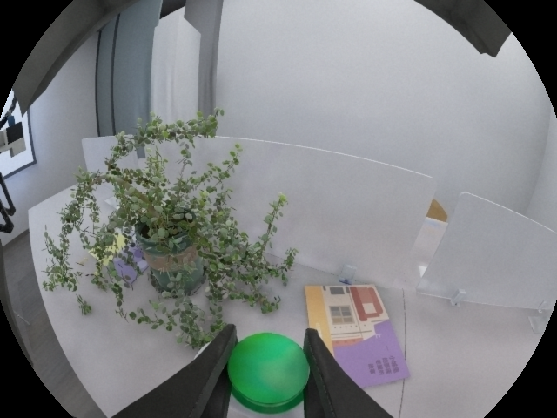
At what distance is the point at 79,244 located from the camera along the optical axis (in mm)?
478

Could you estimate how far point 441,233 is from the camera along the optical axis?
69.8cm

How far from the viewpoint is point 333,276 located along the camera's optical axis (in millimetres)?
500

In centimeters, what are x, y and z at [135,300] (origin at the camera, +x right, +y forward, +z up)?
(-34.4, 36.5, -21.8)

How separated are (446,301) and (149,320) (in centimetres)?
72.5

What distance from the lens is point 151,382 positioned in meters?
0.212

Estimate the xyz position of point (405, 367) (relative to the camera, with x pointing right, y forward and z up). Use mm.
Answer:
(251, 256, -313)

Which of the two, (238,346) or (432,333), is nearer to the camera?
(238,346)

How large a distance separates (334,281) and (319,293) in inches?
2.43

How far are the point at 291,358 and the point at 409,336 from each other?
0.444m

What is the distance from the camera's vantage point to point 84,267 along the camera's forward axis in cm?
40.0

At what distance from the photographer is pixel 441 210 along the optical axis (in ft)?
3.661

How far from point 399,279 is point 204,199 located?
56.9 cm

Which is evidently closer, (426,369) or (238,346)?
(238,346)

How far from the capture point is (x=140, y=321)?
267 mm

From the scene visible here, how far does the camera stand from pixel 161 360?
0.845 ft

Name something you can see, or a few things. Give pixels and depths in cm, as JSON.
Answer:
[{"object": "green potted plant", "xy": [182, 257], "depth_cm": 36.9}]

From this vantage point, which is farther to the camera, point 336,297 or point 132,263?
point 336,297
